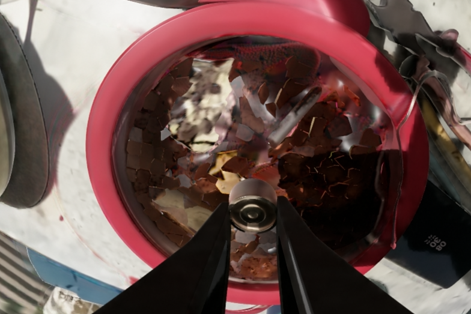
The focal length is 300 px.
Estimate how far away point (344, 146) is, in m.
0.154
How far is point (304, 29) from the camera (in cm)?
12.6
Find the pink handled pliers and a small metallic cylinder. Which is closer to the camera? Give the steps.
Pink handled pliers: pixel (399, 31), depth ≈ 17.3 cm
Small metallic cylinder: pixel (244, 204), depth ≈ 10.6 cm
Compare the depths: 10.6 < 17.3
Closer: small metallic cylinder
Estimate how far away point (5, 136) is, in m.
0.195
